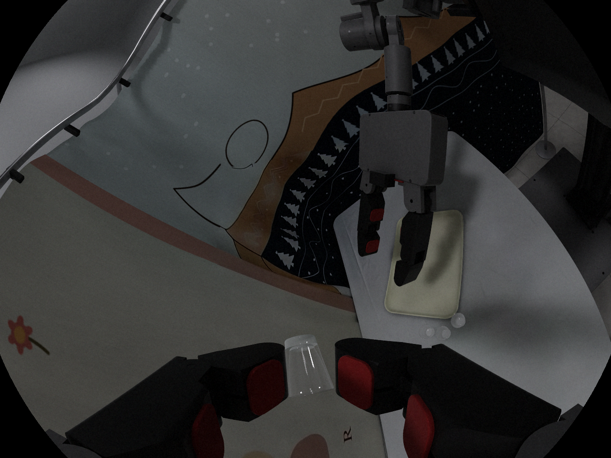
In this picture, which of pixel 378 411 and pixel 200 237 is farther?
pixel 200 237

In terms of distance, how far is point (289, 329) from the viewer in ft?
1.454

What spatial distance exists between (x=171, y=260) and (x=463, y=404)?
1.373ft

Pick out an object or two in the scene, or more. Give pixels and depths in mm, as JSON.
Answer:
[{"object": "clear shot glass", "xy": [309, 377], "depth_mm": 129}]

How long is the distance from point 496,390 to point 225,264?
0.461 metres

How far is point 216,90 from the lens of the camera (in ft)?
1.751

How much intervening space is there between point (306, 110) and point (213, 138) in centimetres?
28.8

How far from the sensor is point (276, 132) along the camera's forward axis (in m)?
0.653

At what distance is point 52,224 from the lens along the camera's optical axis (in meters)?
0.194

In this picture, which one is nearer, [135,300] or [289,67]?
[135,300]

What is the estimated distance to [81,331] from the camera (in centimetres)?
17.3

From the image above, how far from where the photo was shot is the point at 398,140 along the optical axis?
0.322 metres

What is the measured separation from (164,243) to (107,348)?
217 mm

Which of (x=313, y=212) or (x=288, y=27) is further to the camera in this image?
(x=313, y=212)

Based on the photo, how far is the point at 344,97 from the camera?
58.3 cm

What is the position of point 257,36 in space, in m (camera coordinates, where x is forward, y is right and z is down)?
(0.432, -0.126, -0.499)

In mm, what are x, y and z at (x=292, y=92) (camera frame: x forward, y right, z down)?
(567, -36, -389)

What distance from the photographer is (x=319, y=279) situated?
664mm
